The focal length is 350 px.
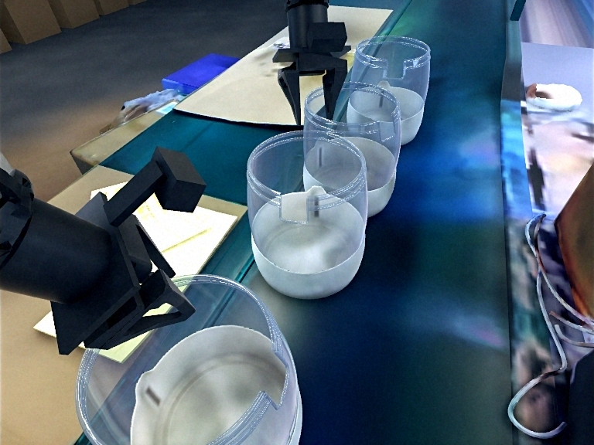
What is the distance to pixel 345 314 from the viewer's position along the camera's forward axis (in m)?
0.486

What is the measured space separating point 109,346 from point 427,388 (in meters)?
0.346

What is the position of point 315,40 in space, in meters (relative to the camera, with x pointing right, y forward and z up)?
(0.021, 0.414, 0.214)

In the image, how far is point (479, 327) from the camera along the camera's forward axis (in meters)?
0.467

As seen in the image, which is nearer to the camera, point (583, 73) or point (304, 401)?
point (304, 401)

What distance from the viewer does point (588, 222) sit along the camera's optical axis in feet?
1.622

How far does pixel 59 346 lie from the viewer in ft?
0.735

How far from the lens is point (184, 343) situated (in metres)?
0.388

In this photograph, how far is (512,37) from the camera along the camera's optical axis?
125.5cm

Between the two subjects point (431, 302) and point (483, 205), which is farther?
point (483, 205)

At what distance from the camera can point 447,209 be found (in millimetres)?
630

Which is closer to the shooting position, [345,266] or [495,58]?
[345,266]

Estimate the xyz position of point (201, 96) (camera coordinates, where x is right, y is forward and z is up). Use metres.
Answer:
(-0.261, 0.962, 0.345)

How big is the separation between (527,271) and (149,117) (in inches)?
42.23

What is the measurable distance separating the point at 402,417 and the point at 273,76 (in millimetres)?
946

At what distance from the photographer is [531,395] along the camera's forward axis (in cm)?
40.2

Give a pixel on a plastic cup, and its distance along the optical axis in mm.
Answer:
(289, 192), 558 mm

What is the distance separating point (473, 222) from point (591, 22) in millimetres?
1353
